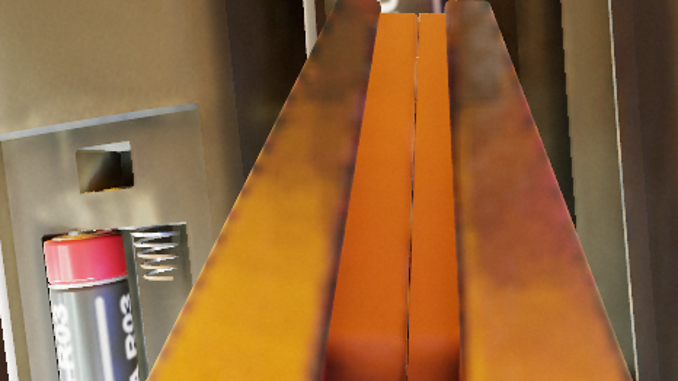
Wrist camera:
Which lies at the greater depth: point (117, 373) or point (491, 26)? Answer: point (117, 373)
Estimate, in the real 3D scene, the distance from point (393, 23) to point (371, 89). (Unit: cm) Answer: 1.3
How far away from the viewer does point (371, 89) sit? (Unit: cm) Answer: 5.7
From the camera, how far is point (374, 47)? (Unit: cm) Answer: 6.4
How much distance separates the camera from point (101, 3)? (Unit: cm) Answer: 11.3
